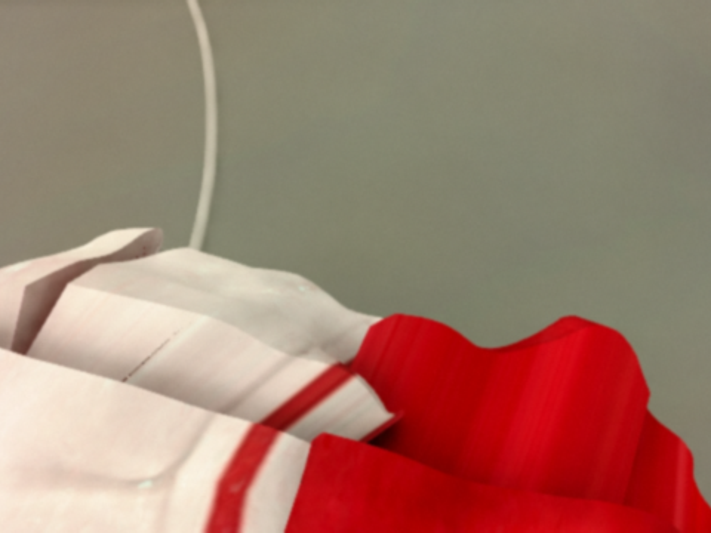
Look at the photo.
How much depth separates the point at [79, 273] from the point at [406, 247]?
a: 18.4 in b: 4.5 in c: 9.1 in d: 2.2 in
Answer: c: 9.1 in
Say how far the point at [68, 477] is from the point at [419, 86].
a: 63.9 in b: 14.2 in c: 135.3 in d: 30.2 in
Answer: b: 14.2 in
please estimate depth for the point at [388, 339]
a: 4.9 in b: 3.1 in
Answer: a: 4.9 in
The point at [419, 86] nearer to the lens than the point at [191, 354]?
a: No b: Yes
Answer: a: No
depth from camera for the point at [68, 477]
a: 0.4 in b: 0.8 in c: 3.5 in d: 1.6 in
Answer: c: 3.5 in
